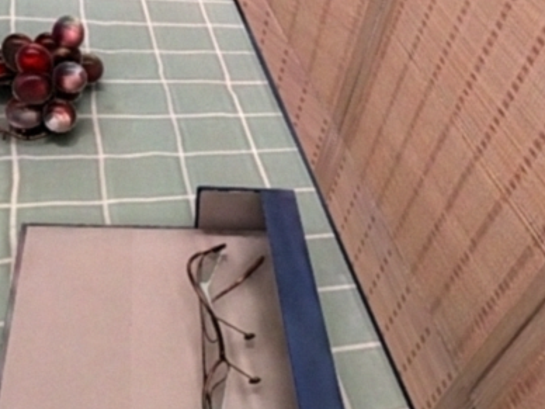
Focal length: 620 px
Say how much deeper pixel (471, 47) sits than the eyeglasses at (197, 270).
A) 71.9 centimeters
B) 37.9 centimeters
B) 37.9 centimeters
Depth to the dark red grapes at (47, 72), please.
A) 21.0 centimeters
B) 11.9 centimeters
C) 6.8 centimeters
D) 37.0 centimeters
D) 37.0 centimeters
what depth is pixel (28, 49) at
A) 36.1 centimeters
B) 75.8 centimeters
A) 36.1 centimeters
